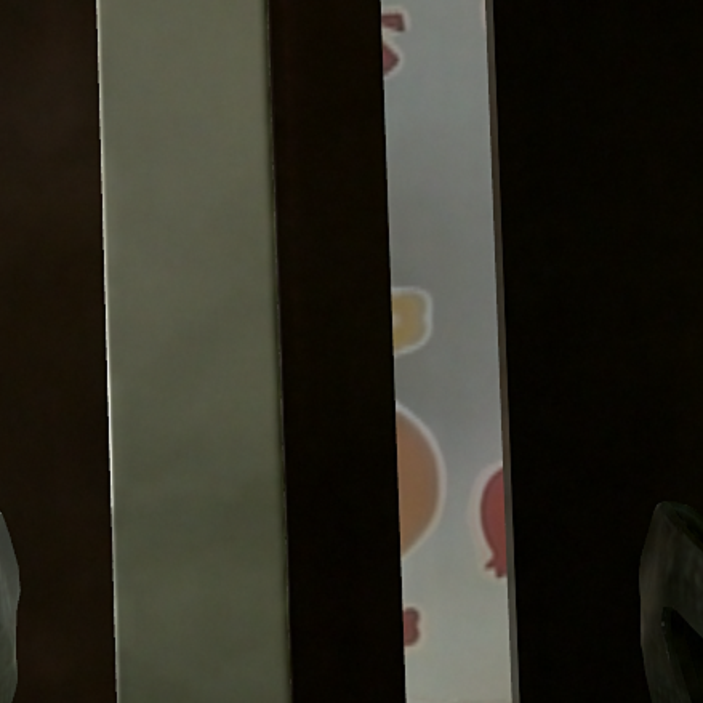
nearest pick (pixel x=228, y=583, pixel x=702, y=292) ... Pixel x=228, y=583.
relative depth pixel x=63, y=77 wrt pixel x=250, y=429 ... 17.8 cm.
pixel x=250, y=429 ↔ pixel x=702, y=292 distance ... 23.5 cm.
